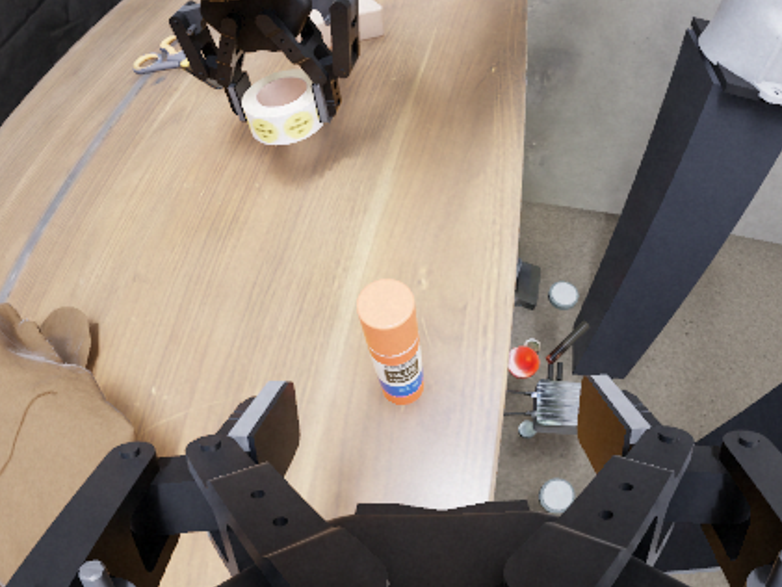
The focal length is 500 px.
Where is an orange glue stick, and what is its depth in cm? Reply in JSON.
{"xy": [405, 370], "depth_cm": 26.2}
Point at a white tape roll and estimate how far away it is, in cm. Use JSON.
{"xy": [277, 110], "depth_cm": 33.5}
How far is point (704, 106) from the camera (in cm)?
52.5
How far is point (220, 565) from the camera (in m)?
0.253
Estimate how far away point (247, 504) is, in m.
0.073
